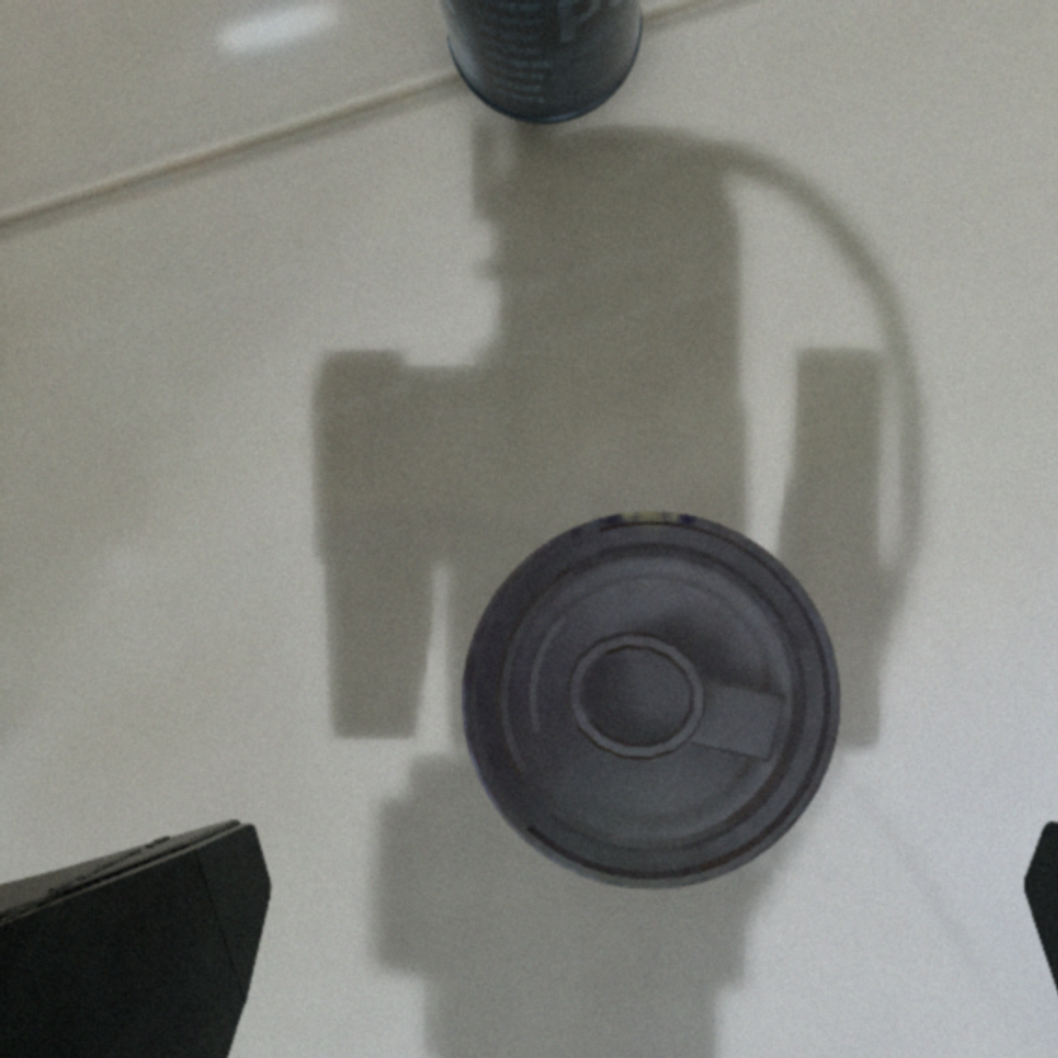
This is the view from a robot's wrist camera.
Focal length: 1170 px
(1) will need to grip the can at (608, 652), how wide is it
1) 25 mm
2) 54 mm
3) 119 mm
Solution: 2
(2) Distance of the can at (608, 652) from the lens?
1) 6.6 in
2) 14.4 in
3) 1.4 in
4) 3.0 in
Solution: 1
